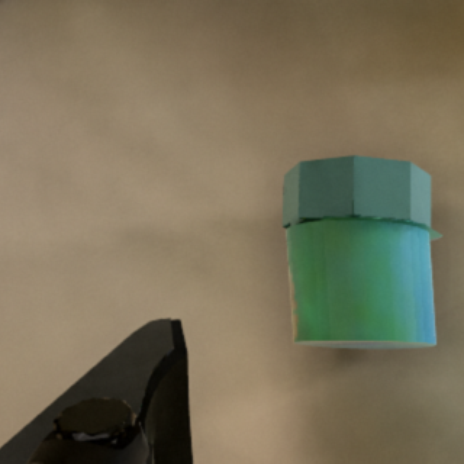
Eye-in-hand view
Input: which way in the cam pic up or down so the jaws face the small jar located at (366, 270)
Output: up
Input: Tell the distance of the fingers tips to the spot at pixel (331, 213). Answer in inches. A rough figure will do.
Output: 1 inch
